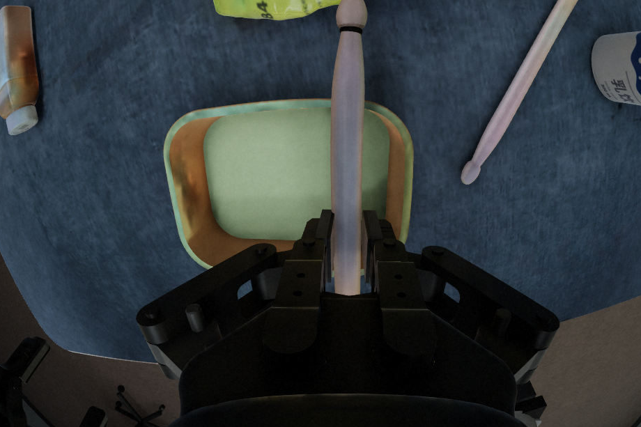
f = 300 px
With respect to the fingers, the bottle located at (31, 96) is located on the left.
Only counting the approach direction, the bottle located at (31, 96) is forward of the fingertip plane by 7.6 centimetres.
